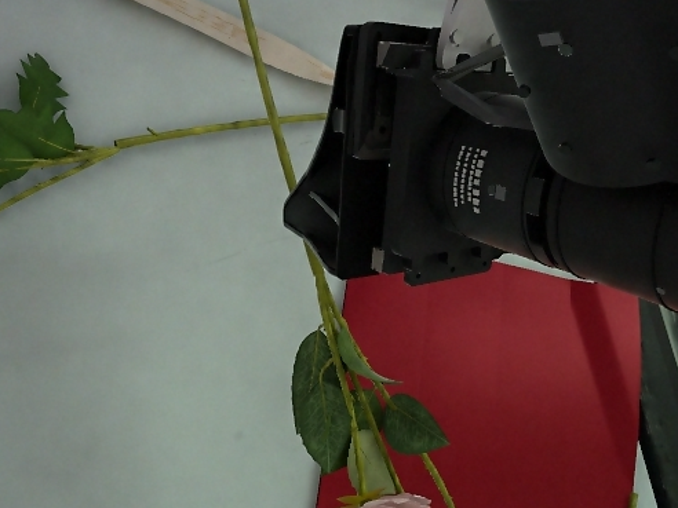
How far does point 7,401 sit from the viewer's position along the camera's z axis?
385 millimetres

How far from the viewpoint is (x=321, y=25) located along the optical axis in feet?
1.73

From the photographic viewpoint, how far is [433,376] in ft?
1.60

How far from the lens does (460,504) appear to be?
18.57 inches

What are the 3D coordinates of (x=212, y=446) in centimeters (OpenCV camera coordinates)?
(-7.9, 12.0, 42.2)

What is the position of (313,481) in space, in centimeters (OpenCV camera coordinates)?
(-1.7, 14.8, 44.0)

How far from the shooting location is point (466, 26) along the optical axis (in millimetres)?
243

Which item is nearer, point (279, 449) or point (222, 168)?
point (279, 449)

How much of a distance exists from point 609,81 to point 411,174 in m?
0.10

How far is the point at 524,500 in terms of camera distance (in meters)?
0.49

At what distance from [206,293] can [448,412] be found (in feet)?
0.63

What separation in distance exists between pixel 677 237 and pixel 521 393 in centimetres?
35.5

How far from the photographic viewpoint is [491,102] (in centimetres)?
24.3

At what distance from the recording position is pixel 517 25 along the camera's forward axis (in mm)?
152

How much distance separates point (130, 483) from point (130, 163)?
201 mm

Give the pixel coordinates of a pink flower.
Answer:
(320, 421)

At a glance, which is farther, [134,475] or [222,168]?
[222,168]

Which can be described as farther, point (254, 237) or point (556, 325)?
point (556, 325)
